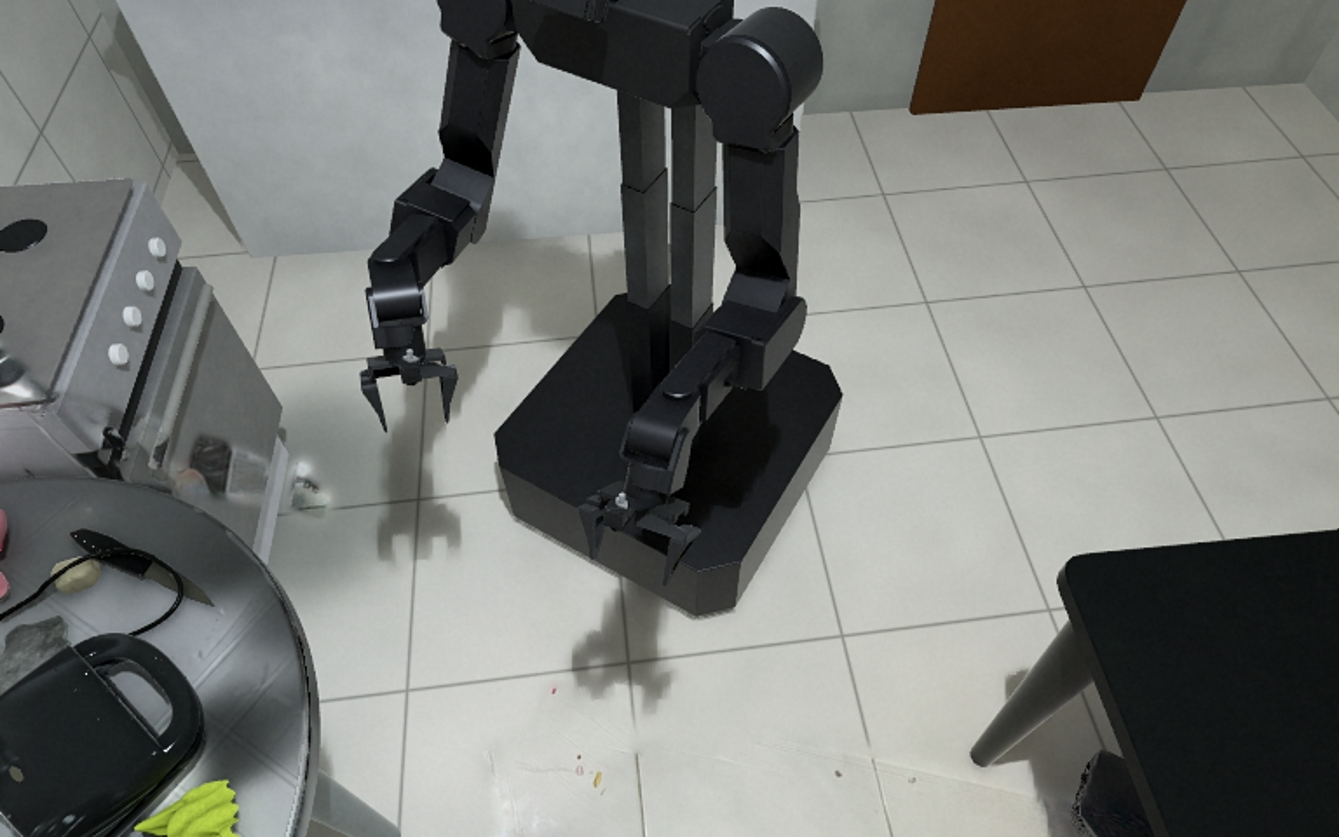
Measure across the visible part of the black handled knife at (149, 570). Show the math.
Actual span: about 10.4 cm
Edges: (105, 556), (174, 579)
Span in the image = sqrt((174 - 105)^2 + (579 - 556)^2) = 73 px
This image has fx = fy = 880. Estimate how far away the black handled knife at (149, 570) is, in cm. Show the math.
Depth = focal length * actual span / span in the image = 880 * 10.4 / 73 = 125.4 cm
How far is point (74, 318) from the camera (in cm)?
128.4
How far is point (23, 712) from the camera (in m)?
1.01
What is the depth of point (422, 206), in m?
1.32
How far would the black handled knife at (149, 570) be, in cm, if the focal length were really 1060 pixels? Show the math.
Depth = focal length * actual span / span in the image = 1060 * 10.4 / 73 = 151.0 cm
